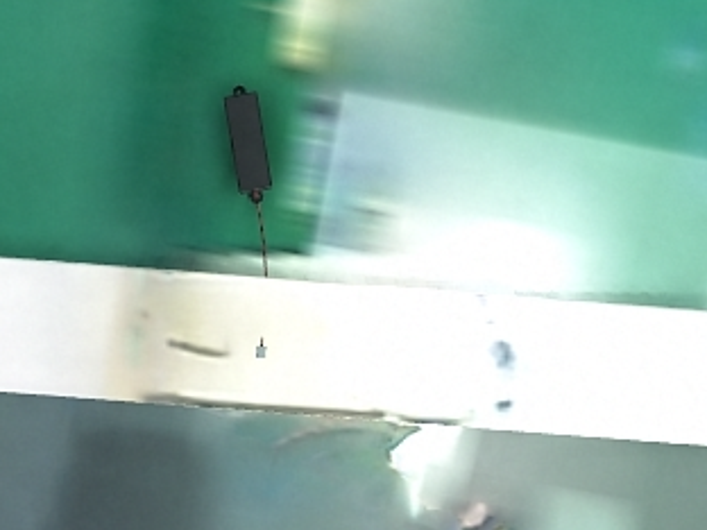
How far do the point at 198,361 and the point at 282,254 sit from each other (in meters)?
0.039

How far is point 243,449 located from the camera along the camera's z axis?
25.7cm

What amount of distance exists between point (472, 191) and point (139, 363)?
0.108 m

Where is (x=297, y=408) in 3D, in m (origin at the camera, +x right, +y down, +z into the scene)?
(-0.016, 0.042, 0.256)

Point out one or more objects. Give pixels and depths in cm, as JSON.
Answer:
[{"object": "black component", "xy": [248, 132], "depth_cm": 25.0}, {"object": "white conveyor rail", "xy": [395, 361], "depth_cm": 25.9}]

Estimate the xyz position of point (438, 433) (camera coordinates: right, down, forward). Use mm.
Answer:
(25, 51, 263)

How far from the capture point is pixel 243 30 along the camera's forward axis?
0.850 ft

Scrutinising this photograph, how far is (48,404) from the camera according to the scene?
0.250 metres

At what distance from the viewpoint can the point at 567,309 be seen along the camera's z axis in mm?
264

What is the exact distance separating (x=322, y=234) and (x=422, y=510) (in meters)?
0.087

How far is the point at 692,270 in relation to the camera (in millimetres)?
275

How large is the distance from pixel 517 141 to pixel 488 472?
9.6cm

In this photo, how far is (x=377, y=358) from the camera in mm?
258

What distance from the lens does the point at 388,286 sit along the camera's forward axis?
260 millimetres

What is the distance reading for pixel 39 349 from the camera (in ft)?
0.811
